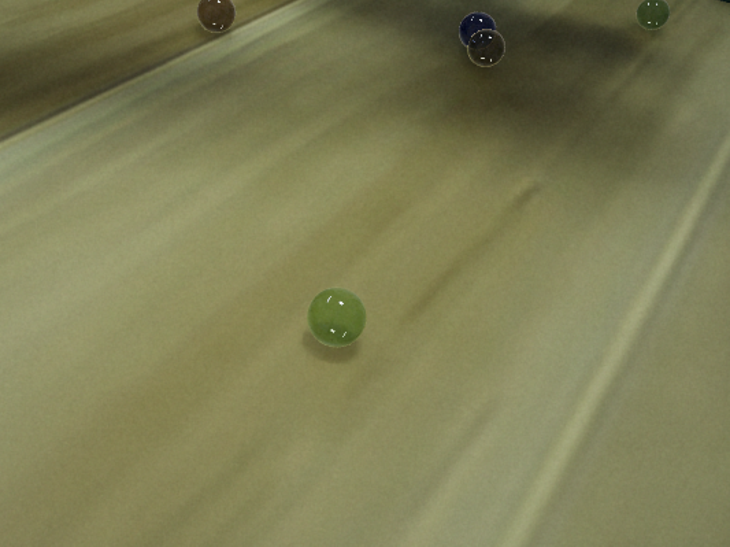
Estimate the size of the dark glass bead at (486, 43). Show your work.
Actual span ≈ 1.4 cm
Endpoints: (486, 28), (486, 66)
Span in pixels = 66 − 28 = 38 px
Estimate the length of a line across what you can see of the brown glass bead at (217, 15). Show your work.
Actual span ≈ 1.4 cm
Endpoints: (197, 15), (235, 15)
Span in pixels = 235 − 197 = 38 px
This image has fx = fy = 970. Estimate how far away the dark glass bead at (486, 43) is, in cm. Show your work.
Depth = focal length × actual span / span in pixels = 970 × 1.4 / 38 = 35.7 cm
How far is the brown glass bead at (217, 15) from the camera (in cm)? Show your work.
Depth = focal length × actual span / span in pixels = 970 × 1.4 / 38 = 35.7 cm
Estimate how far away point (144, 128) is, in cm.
30.3
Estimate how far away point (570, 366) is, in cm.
24.3
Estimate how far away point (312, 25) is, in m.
0.386
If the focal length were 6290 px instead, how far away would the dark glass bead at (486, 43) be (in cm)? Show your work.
Depth = focal length × actual span / span in pixels = 6290 × 1.4 / 38 = 231.7 cm
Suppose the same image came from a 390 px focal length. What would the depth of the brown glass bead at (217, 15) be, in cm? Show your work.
Depth = focal length × actual span / span in pixels = 390 × 1.4 / 38 = 14.4 cm
